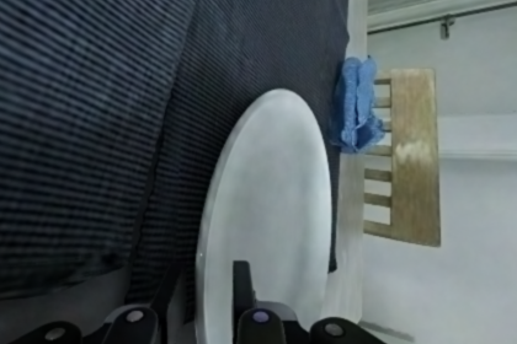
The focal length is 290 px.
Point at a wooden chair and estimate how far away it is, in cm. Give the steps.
Location: (417, 179)
Edge pixels: (401, 69), (401, 240)
Size in the image = 240 - 69 = 171 px
Actual size: about 41.7 cm
Distance = focal length * actual size / size in the image = 290 * 41.7 / 171 = 70.7 cm
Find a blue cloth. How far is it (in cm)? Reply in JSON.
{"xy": [364, 133], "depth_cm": 33.0}
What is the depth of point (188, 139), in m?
0.144
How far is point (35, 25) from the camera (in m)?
0.086
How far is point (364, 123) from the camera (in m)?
0.330
